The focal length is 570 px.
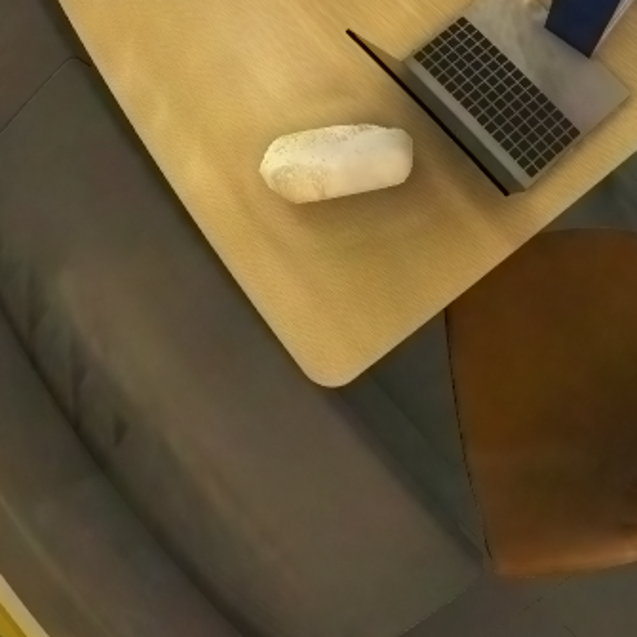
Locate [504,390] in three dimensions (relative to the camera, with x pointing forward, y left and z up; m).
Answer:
(1.023, -0.349, -0.141)

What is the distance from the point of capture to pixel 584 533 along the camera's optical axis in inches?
31.53

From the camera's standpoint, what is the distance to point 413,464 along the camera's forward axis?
150.0 cm

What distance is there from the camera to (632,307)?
0.952 meters

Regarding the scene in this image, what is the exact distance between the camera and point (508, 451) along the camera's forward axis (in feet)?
3.299

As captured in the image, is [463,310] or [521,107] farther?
[463,310]

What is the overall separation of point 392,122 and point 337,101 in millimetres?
92

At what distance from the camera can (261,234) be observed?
2.769 ft

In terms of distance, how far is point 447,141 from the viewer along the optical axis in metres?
0.772

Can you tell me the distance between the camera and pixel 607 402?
3.205 ft

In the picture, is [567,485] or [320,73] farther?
[567,485]

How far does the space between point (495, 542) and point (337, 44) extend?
32.67 inches

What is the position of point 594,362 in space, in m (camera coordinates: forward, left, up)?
(0.985, -0.521, -0.091)

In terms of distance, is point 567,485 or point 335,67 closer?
point 335,67

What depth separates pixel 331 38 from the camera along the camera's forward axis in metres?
0.807

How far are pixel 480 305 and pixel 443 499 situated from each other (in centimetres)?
69.4

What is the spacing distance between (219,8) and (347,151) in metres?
0.391
